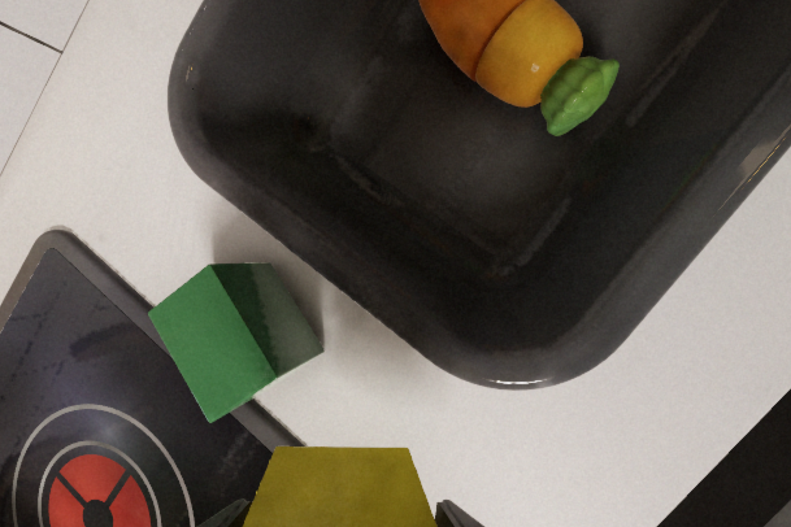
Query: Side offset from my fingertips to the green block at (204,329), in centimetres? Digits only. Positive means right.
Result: -3.9
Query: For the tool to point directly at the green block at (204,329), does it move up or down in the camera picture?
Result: up
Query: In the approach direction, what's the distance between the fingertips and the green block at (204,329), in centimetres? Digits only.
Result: 4.5
